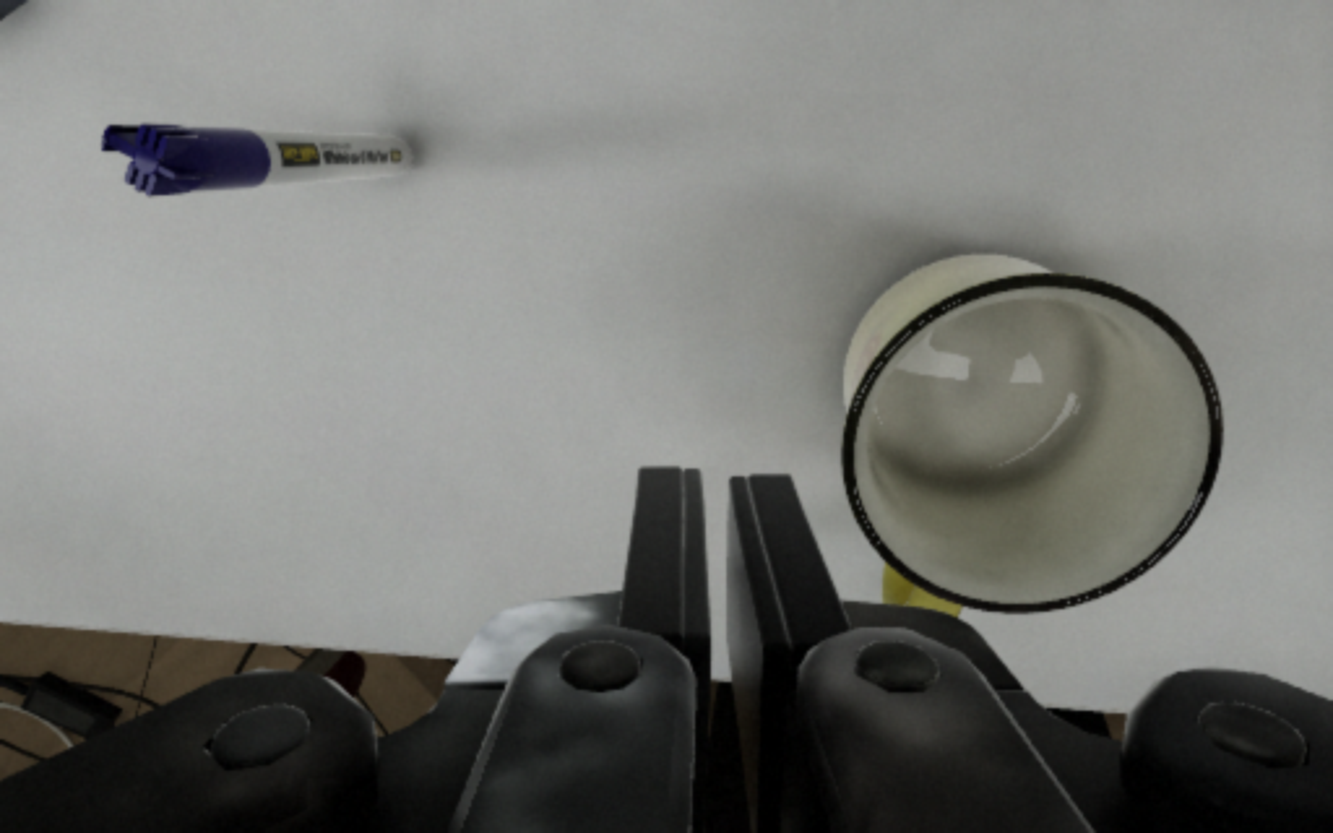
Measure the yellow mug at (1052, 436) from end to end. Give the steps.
Real size ≈ 9.6 cm
Endpoints: (843, 436), (1223, 436)
Size in the image = 1223 − 843 = 380 px
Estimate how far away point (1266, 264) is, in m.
0.289
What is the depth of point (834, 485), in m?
0.334
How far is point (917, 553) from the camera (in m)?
0.250
